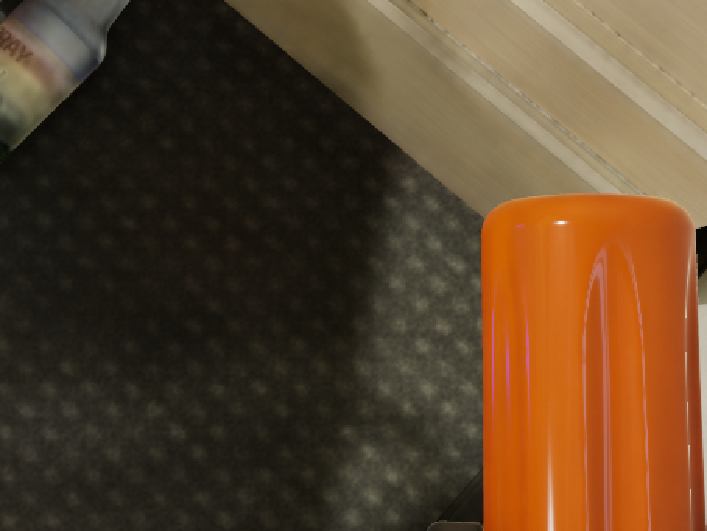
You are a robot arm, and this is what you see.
Prompt: Say how far the spray bottle @ (x=22, y=83) is from the spot at pixel (x=167, y=270). In mm, please. Number only.
Response: 208

Prompt: What's the spatial distance between the spot at pixel (x=548, y=21) and the spot at pixel (x=0, y=206), in mm? Number only.
Response: 619

Prompt: Say whether the spot at pixel (x=167, y=270) is located less than 2000 mm from the camera that shot this.
Response: Yep.

Prompt: If you measured from the camera, how much farther would the spray bottle @ (x=22, y=83) be than the spot at pixel (x=548, y=21), in mm? Number only.
Response: 387

